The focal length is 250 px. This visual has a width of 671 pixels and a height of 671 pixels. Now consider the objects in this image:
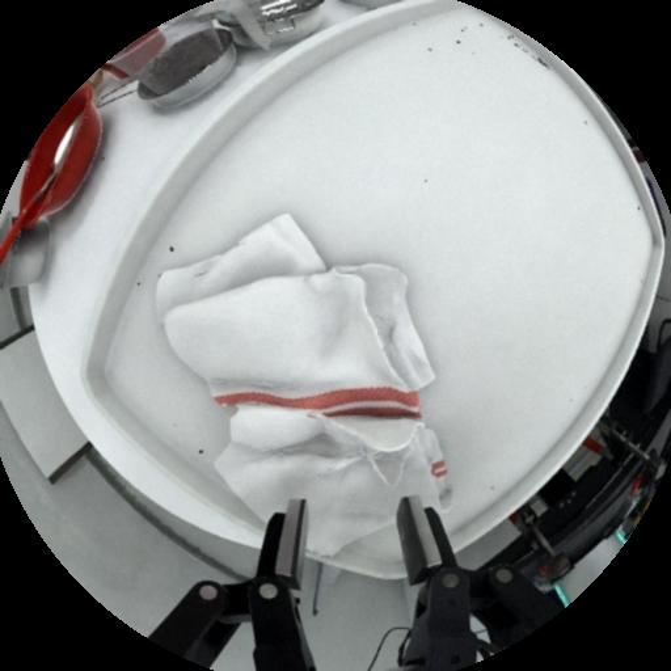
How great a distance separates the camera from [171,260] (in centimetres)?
14.4

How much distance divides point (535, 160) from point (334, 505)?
12.86 inches

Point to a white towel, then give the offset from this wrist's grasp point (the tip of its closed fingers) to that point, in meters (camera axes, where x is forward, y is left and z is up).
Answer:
(237, 317), offset (0.040, 0.062, 0.085)

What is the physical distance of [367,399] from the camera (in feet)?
0.485

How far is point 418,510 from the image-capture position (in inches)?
2.97

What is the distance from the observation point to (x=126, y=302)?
5.76 inches

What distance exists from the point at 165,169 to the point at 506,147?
9.75 inches

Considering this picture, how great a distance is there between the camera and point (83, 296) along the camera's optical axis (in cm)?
15.5

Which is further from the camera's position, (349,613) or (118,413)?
(349,613)

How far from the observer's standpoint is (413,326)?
0.149 meters

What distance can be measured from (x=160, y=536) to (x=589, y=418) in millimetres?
1089

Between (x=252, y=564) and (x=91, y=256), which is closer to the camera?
(x=91, y=256)

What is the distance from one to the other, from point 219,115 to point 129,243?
103 millimetres

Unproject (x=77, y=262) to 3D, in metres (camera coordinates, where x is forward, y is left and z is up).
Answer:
(0.146, 0.269, 0.076)

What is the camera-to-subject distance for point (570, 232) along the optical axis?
13.2 centimetres

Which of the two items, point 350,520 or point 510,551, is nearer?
point 350,520

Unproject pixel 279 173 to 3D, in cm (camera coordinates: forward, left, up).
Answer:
(13.2, 3.6, 10.4)

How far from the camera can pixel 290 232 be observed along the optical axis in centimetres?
13.5
